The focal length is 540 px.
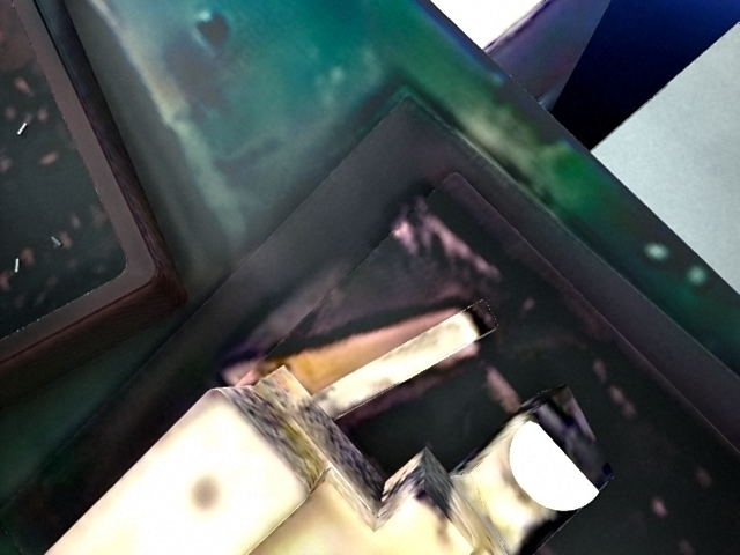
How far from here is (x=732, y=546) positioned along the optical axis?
0.19 metres

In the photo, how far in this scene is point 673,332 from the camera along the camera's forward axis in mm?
220

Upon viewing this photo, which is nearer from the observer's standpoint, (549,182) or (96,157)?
(96,157)

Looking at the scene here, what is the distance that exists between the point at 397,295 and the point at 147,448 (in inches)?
4.85

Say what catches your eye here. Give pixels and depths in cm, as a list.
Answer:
- long rectangular bar [427, 355]: 20.0 cm

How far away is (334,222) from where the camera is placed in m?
0.24

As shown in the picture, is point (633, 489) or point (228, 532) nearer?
point (228, 532)

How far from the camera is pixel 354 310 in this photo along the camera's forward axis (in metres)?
0.22

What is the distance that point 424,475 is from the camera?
16.3 cm

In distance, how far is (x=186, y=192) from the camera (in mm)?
258

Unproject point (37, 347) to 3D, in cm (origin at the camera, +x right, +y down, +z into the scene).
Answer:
(-11.9, 2.5, 19.3)

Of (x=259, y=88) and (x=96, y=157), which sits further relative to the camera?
(x=259, y=88)

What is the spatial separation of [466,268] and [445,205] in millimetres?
28

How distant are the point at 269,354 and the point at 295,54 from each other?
5.87 inches

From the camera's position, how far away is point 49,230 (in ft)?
0.83

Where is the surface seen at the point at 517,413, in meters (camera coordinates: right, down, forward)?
(0.051, 0.047, 0.189)

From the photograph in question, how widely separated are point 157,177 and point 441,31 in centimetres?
15.4

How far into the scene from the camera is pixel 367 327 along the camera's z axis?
0.22 metres
